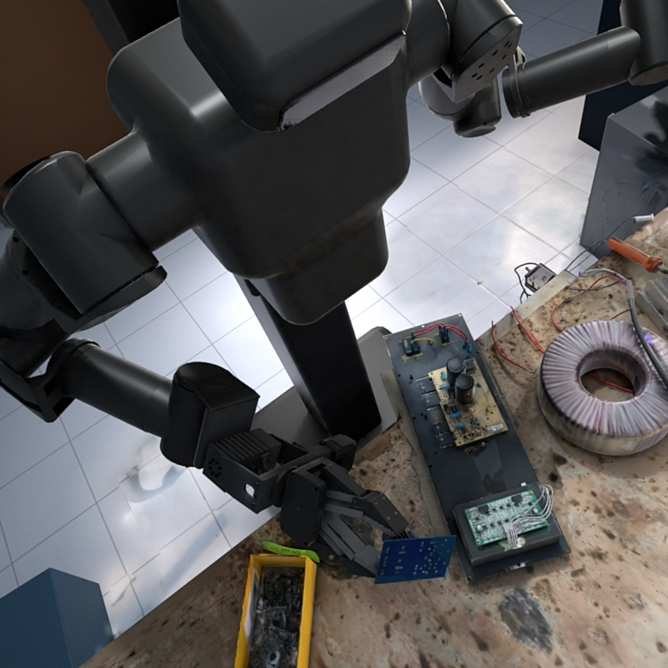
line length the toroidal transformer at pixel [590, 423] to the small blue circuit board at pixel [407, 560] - 411 millimeters
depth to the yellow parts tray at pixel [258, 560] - 842 millimeters
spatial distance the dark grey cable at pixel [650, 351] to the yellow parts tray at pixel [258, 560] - 671 millimeters
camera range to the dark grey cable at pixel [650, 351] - 834 millimeters
